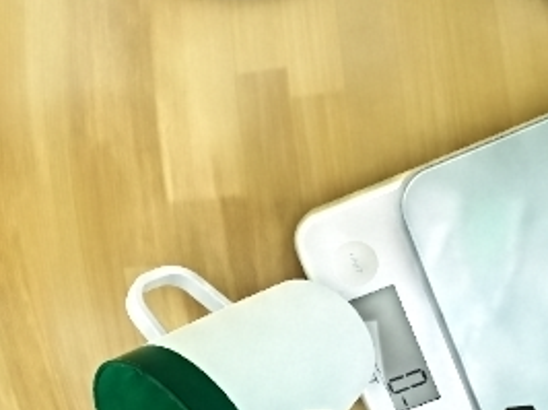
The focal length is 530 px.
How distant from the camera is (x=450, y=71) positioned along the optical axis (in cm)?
23.7

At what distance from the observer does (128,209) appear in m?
0.27

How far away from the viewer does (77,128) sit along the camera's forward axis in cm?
27.5

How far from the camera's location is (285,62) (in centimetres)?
25.1

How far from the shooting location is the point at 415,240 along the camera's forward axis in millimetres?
222

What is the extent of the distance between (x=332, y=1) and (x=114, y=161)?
5.46 inches

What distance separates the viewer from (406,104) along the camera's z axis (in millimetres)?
242

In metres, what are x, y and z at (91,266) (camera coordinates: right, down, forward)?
(-0.101, 0.035, 0.281)

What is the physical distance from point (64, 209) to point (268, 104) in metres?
0.13

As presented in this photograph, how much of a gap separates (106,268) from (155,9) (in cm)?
13.9

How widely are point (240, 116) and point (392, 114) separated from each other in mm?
74

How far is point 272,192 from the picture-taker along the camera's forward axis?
0.26 metres

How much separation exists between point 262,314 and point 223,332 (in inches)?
0.83

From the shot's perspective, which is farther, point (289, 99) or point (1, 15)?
point (1, 15)

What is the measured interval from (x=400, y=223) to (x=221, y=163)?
0.304 ft

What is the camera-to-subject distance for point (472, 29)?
23.3 centimetres

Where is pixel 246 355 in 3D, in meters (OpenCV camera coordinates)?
(-0.010, 0.051, 0.177)

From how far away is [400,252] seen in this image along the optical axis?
9.09 inches

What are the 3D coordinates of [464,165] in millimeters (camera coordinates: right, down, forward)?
(81, -16, 215)

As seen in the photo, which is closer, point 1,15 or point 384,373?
point 384,373
